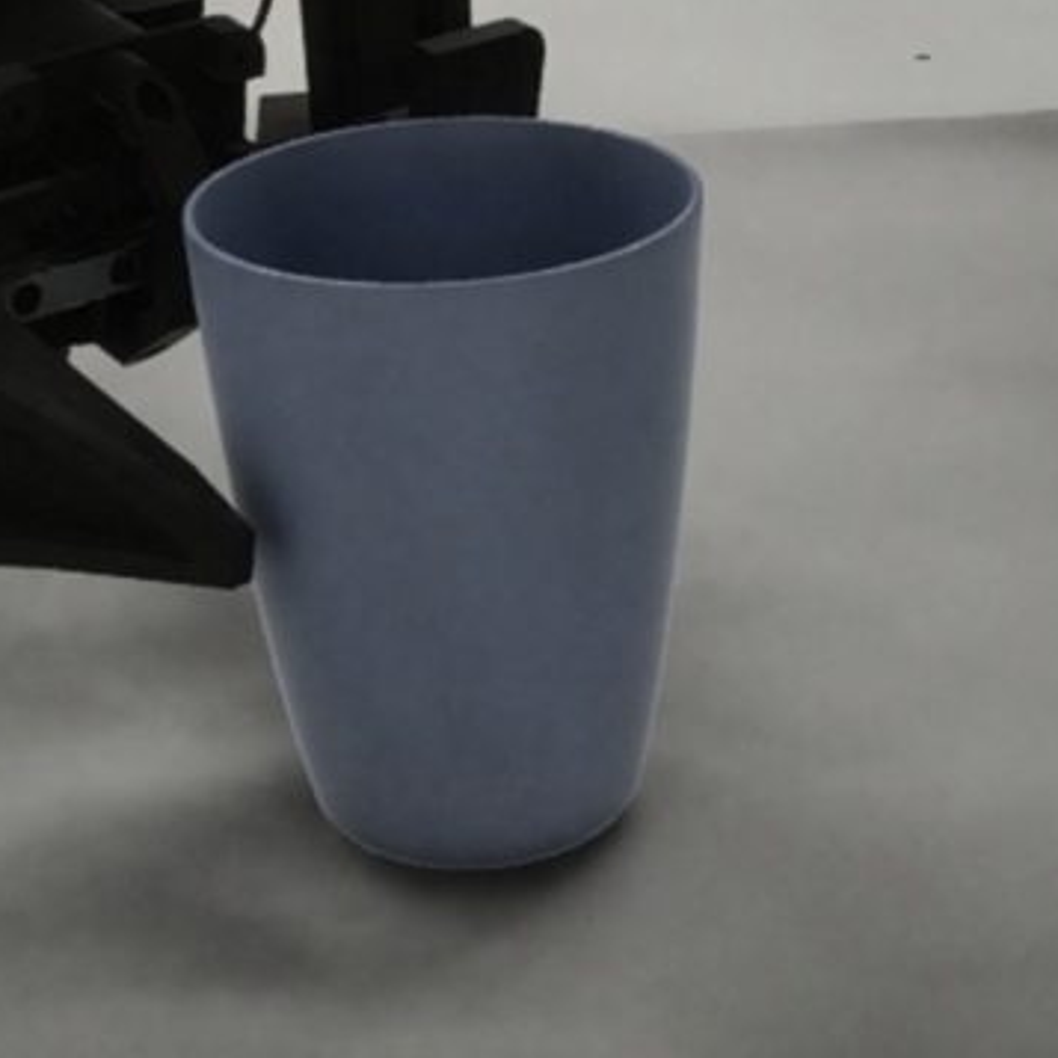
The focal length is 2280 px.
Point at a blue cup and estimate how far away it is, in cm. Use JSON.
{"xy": [529, 360], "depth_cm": 31.3}
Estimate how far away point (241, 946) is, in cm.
35.0
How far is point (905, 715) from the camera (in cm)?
40.1
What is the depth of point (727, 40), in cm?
93.1
